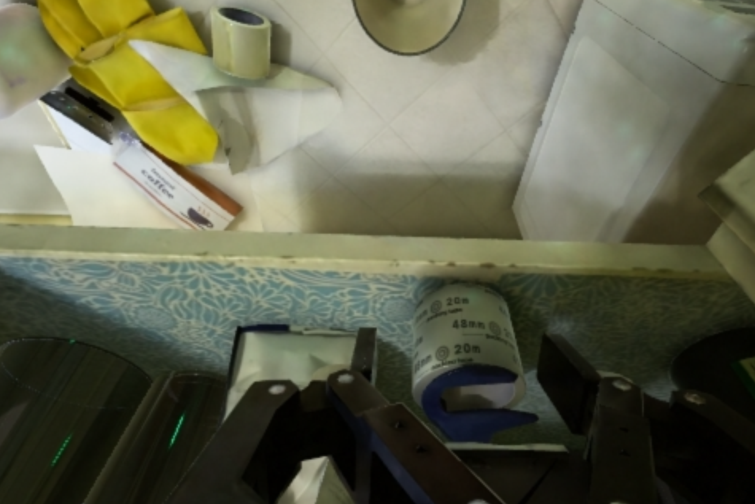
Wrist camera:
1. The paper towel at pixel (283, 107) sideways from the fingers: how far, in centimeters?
Left: 15.7 cm.
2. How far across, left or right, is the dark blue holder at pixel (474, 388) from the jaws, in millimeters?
Right: 17 mm.
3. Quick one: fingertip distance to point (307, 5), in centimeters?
42.7 cm.
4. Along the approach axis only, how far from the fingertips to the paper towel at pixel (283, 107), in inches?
15.5 in.
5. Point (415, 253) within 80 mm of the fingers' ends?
Yep.
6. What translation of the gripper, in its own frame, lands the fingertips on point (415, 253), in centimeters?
Left: 1.4 cm, up: 3.0 cm, forward: 4.6 cm.
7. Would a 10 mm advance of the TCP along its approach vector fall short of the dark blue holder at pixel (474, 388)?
Yep.
